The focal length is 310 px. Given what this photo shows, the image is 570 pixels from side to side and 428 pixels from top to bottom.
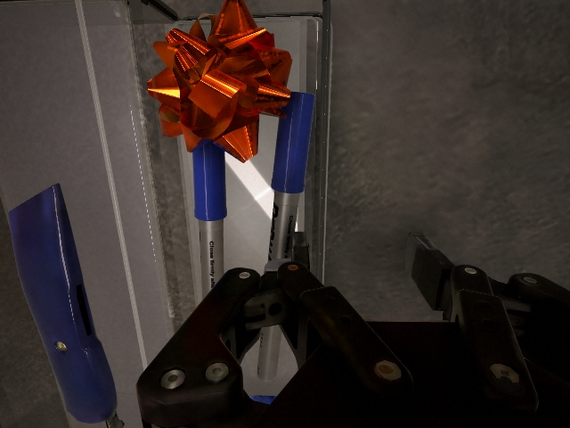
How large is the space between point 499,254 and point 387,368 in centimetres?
14.7

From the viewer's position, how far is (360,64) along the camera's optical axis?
156 mm

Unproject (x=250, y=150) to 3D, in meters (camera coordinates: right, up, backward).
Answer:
(-0.015, 0.027, -0.134)

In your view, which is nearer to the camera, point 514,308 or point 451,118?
point 514,308

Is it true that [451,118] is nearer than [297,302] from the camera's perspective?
No

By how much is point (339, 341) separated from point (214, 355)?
1.25 inches

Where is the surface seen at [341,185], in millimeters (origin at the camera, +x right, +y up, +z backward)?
(32, 16, -175)

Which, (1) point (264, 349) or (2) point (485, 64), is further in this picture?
(1) point (264, 349)

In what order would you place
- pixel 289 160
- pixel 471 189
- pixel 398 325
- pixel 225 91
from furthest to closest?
pixel 471 189 → pixel 289 160 → pixel 225 91 → pixel 398 325

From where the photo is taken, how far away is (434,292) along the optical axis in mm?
134

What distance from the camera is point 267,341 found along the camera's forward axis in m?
0.186

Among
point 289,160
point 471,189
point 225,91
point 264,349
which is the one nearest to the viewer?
point 225,91

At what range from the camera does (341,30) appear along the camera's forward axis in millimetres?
152

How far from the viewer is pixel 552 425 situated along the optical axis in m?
0.063

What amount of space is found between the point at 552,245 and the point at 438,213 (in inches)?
2.58

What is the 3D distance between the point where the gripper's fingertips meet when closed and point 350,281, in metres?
0.034

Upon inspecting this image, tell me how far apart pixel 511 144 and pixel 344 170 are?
0.085 meters

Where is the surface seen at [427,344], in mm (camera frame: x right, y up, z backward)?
(39, -36, -85)

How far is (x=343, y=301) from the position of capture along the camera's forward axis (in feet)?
0.305

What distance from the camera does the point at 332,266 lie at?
0.630 feet

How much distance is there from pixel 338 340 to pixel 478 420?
3.2 centimetres

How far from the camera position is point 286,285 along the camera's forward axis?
0.367ft

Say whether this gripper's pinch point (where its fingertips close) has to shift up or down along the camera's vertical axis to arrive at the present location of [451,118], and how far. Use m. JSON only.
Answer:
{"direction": "up", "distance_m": 0.066}

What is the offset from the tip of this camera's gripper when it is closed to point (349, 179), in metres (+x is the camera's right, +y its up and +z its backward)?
(-0.002, 0.037, -0.005)

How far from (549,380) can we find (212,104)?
0.446 ft

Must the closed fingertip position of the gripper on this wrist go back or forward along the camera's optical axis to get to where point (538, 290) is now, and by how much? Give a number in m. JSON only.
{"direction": "back", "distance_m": 0.063}

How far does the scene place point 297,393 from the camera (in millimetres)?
71
